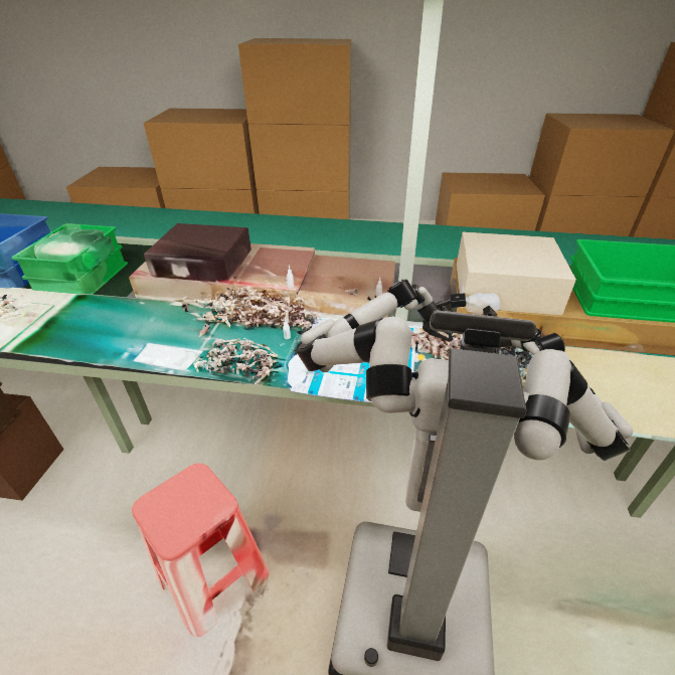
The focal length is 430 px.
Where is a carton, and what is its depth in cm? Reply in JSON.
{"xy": [501, 269], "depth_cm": 146.8}
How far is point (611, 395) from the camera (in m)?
1.327
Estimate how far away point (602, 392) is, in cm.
133.7
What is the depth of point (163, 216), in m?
2.390
